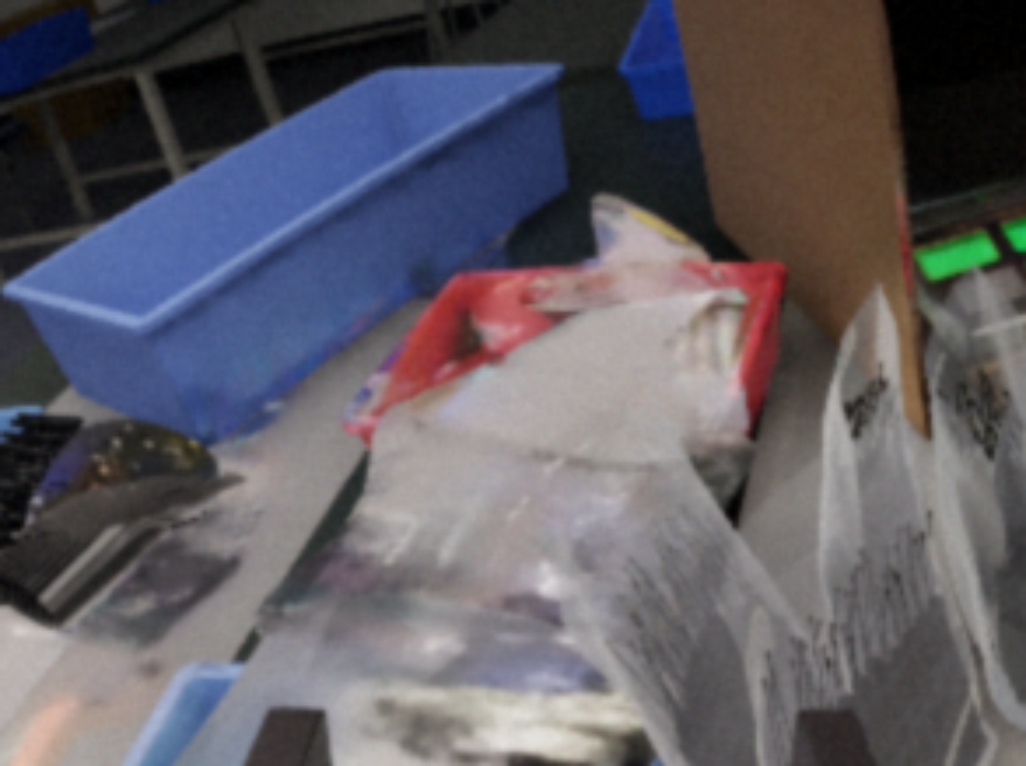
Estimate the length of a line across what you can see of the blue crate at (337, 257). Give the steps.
Physical size ≈ 62.3 cm
Edges: (73, 387), (556, 85)
Apparent size = √((556 - 73)² + (387 - 85)²) = 570 px
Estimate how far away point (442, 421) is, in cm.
76.5
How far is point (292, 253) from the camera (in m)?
1.009
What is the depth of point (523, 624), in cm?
59.3
